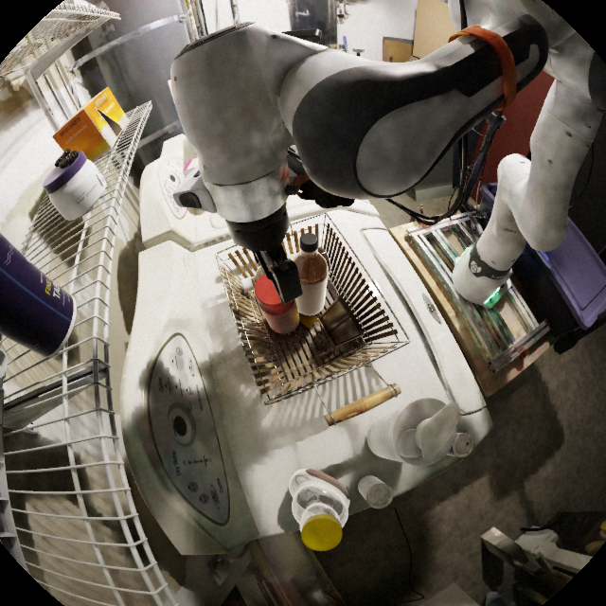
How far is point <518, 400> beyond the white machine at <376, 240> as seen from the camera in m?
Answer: 0.504 m
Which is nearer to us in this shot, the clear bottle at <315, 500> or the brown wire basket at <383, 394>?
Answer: the clear bottle
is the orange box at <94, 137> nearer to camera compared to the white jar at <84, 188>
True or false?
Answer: false
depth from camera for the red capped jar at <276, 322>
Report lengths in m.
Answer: 0.472 m
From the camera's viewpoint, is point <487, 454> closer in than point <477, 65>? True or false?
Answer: false
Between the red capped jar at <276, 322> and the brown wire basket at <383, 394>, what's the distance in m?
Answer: 0.227 m
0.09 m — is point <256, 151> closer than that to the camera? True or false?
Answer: false
